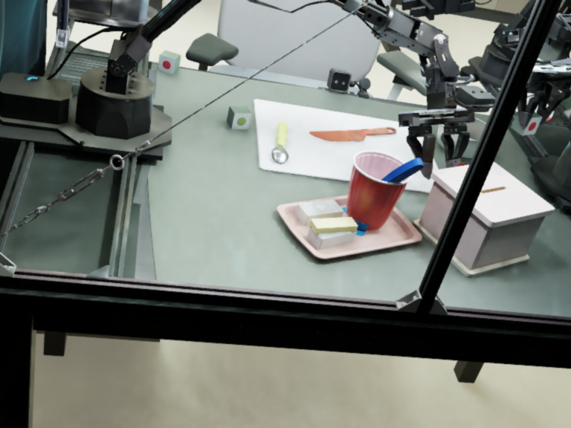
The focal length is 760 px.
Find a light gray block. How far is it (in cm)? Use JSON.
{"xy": [320, 241], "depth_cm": 117.8}
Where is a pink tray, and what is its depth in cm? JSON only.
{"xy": [399, 226], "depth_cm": 129.4}
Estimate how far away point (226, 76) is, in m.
1.64
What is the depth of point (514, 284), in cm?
122.9
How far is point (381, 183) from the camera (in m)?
1.19
